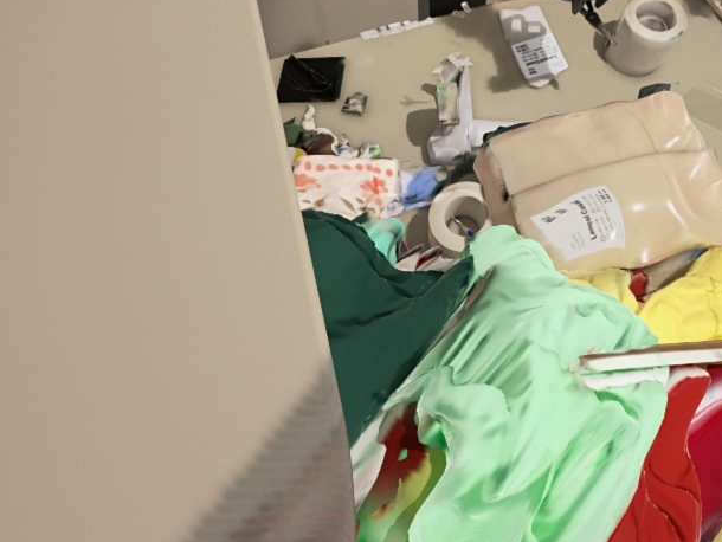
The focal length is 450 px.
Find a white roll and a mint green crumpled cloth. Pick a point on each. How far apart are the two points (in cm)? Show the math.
White roll: at (630, 51), depth: about 90.3 cm
Mint green crumpled cloth: at (523, 419), depth: about 40.8 cm
Gap in the image plane: about 66.0 cm
Depth gap = 90.3 - 40.8 = 49.5 cm
Straight-line distance = sqrt(gap in the image plane^2 + depth gap^2) = sqrt(66.0^2 + 49.5^2) = 82.5 cm
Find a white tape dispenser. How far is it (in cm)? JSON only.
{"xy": [453, 139], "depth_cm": 90.1}
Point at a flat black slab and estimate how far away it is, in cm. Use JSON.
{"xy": [327, 64], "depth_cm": 100.4}
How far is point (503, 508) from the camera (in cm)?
37.2
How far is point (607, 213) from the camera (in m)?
0.665
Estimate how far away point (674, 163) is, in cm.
69.4
